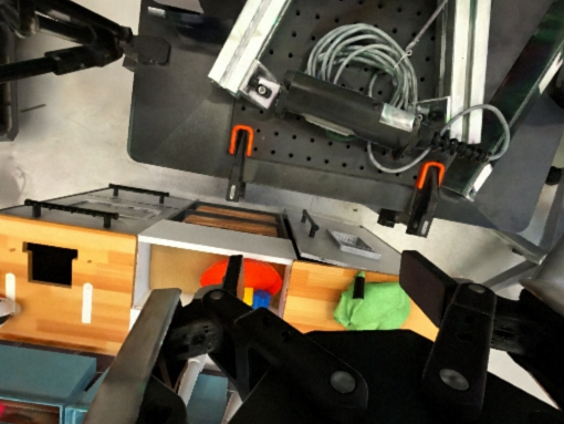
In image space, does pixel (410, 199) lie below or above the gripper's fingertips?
Above.
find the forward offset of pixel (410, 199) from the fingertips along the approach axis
Roughly 25.0 centimeters.
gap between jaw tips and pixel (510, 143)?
Roughly 41.2 centimeters.
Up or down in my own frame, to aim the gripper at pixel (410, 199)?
Down.
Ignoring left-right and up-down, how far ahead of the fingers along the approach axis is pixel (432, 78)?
Roughly 25.1 centimeters.
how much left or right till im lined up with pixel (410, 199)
Right 18.5 centimeters.
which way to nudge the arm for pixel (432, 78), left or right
Right.
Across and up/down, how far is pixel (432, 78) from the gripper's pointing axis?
Right 19.1 centimeters, up 14.2 centimeters.
